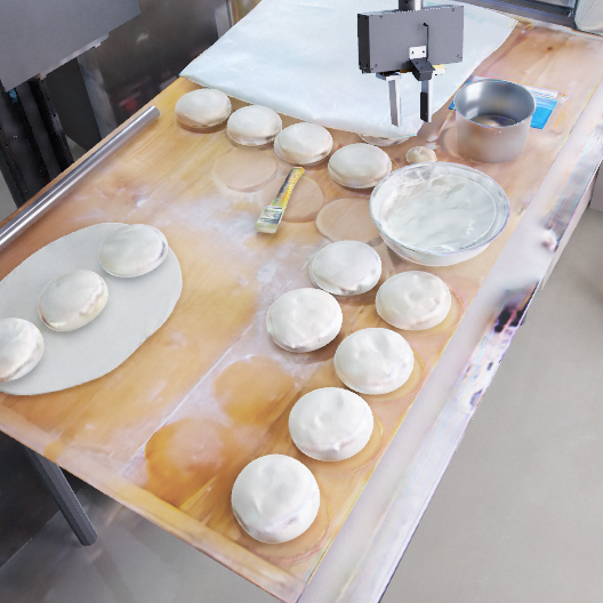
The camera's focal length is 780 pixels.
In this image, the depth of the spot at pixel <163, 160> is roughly 4.5 ft.
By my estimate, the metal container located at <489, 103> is 4.4 ft from the camera.
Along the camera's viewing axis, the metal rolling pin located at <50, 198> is 4.2 ft out.
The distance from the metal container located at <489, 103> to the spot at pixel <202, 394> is 2.4 ft.
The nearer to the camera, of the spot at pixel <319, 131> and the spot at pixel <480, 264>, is the spot at pixel <480, 264>.
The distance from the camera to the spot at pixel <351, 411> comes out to 3.1 ft.
